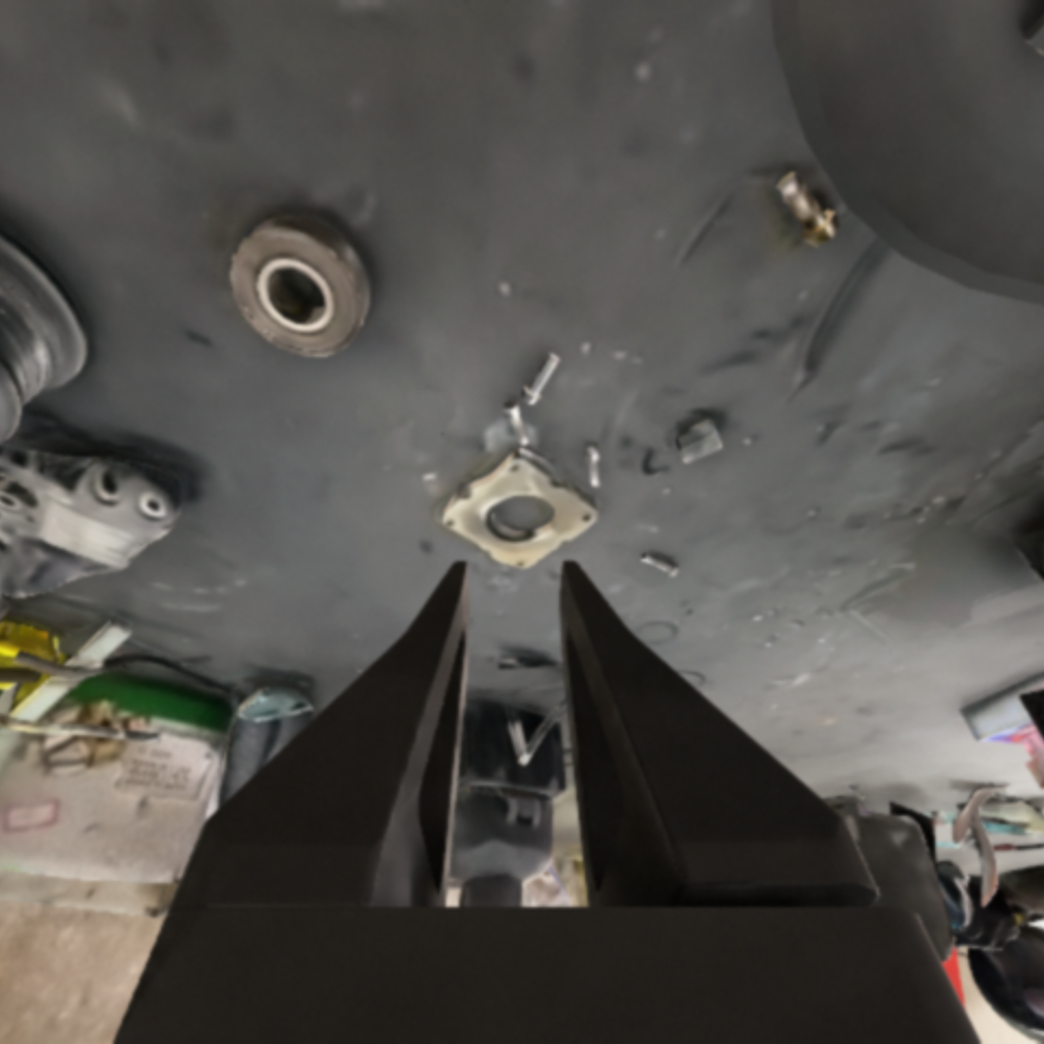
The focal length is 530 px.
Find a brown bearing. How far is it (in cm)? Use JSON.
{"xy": [325, 325], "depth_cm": 14.9}
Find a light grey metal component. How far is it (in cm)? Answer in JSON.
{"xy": [53, 510], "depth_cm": 19.3}
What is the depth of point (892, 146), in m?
0.077
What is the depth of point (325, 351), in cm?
15.5
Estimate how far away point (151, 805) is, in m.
0.294
